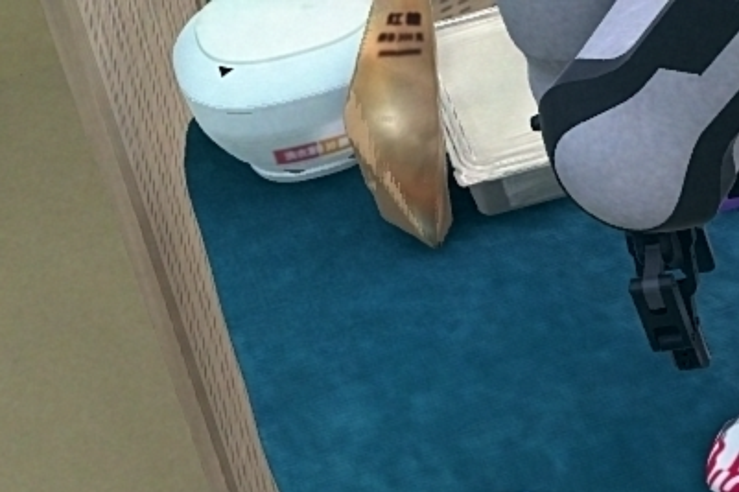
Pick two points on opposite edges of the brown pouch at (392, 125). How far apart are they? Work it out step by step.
True span ≈ 6.9 cm
Edges: (344, 130), (443, 120)
Span in the image = √((443 − 344)² + (130 − 120)²) = 100 px
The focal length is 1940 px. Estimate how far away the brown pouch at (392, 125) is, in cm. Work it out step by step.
Distance from the camera = focal length × true span ÷ span in the image = 1940 × 6.9 ÷ 100 = 133.9 cm
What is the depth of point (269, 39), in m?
1.372
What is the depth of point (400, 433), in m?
1.293
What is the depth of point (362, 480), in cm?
127.2
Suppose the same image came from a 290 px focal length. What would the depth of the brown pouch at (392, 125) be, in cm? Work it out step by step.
Distance from the camera = focal length × true span ÷ span in the image = 290 × 6.9 ÷ 100 = 20.0 cm
